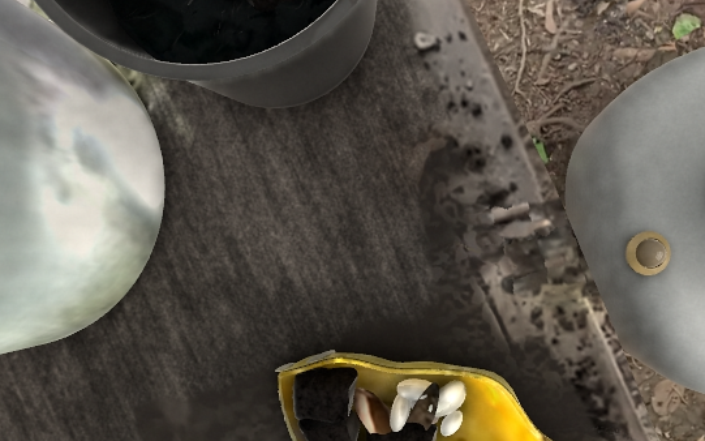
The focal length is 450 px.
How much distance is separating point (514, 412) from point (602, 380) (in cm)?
5.8

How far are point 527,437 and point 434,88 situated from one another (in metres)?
0.190

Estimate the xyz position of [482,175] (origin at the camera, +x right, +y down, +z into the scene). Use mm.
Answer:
(74, -23, 242)

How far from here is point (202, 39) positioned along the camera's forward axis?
0.701ft

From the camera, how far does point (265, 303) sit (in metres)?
0.256

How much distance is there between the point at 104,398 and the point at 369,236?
17.4cm

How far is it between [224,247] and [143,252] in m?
0.041

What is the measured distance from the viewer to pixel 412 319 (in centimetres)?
24.2

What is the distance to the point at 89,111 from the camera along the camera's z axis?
218mm

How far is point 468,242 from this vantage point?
9.47 inches

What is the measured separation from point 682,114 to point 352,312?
2.064ft

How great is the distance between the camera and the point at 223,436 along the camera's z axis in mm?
254

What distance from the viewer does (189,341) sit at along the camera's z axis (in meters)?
0.261

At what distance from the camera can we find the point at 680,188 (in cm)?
59.5

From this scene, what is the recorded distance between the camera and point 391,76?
253 millimetres

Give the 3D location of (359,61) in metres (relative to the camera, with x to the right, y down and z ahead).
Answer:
(0.007, -0.083, 0.253)

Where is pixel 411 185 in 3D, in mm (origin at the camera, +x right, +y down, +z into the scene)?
(35, -17, 247)
